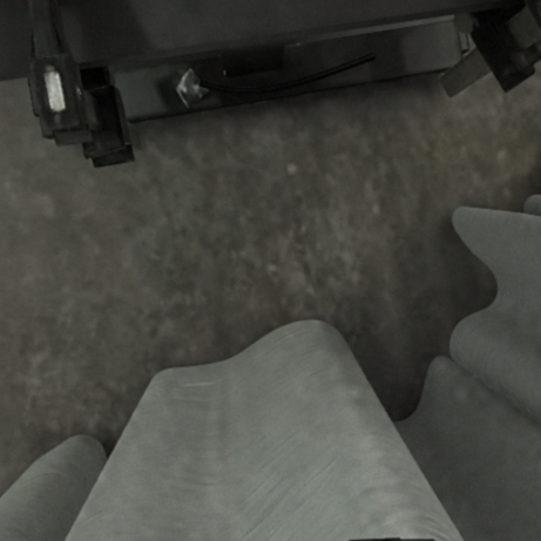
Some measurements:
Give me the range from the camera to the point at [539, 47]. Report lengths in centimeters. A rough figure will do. 46 centimeters, roughly.
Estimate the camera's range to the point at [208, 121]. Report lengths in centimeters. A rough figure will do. Close to 127 centimeters.
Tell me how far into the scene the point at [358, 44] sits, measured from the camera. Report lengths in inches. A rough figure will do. Depth: 46 inches.
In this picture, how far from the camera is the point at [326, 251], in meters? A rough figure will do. Its depth is about 1.29 meters.
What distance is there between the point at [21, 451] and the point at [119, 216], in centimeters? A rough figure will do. Somewhere around 39 centimeters.
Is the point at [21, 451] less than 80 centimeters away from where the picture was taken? no
